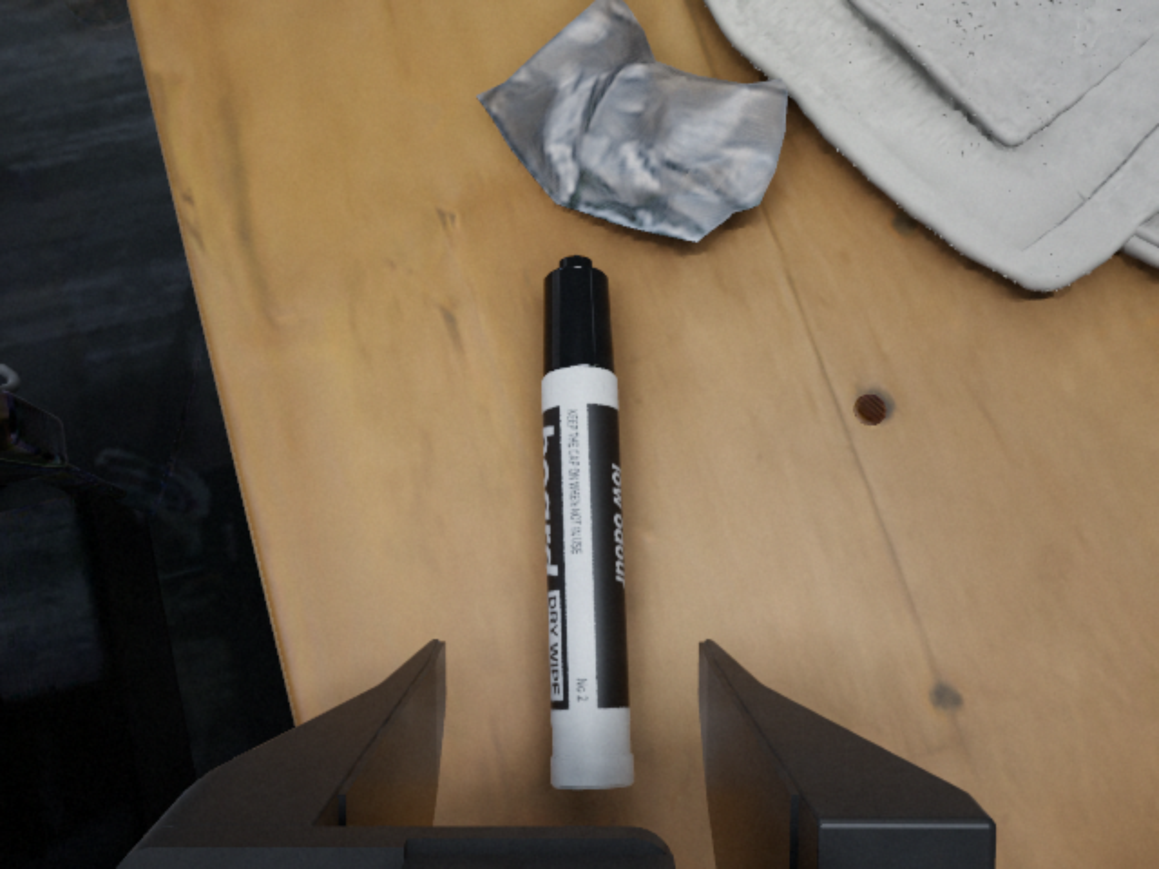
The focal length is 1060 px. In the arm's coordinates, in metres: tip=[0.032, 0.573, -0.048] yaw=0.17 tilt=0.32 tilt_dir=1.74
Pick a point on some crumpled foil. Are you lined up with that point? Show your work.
Crumpled foil: pixel (678, 129)
Going straight down, the gripper lands at: (573, 675)
Error right in the picture ≈ 0.026 m
Error up in the picture ≈ 0.129 m
Picture right, in the arm's axes = (cos(yaw), sin(yaw)) = (cos(0.17), sin(0.17)) = (0.986, 0.169)
Picture up, in the arm's axes = (-sin(yaw), cos(yaw)) = (-0.169, 0.986)
Move = error right · picture right + error up · picture up = 0.026 · (0.986, 0.169) + 0.129 · (-0.169, 0.986) = (0.004, 0.132) m
New position = tip + move = (0.032, 0.573) + (0.004, 0.132) = (0.036, 0.705) m
Distance to move = √(0.004² + 0.132²) = 0.132 m
Lined up (within 0.02 m)? 0.132 ≥ 0.02, so no
